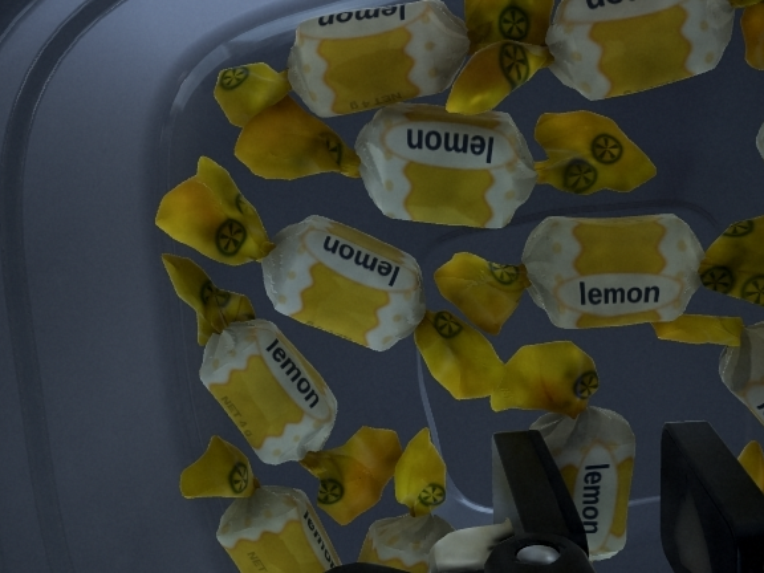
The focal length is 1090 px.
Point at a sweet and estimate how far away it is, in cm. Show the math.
Pixel: (588, 63)
Edge pixels: (465, 63), (731, 31)
Size in the image = √((731 - 465)² + (63 - 31)²) = 268 px
Real size ≈ 3.8 cm
Depth = focal length · real size / size in the image = 1090 · 3.8 / 268 = 15.5 cm
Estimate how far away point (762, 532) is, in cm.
13.2
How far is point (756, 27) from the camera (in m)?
0.153
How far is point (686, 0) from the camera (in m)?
0.149
